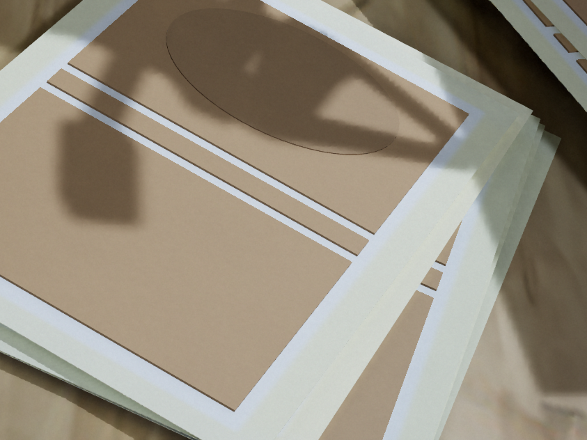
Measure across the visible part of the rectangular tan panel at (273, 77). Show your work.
Actual size ≈ 9.6 cm
Edge pixels: (167, 28), (397, 134)
Size in pixels = √((397 − 167)² + (134 − 28)²) = 253 px
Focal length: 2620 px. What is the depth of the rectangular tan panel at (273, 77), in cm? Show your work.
Distance from the camera = focal length × actual size ÷ size in pixels = 2620 × 9.6 ÷ 253 = 99.4 cm
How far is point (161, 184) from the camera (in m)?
0.922
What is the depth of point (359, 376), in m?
0.878
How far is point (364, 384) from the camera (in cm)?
87.7
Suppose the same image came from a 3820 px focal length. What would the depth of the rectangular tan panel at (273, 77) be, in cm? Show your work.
Distance from the camera = focal length × actual size ÷ size in pixels = 3820 × 9.6 ÷ 253 = 144.9 cm
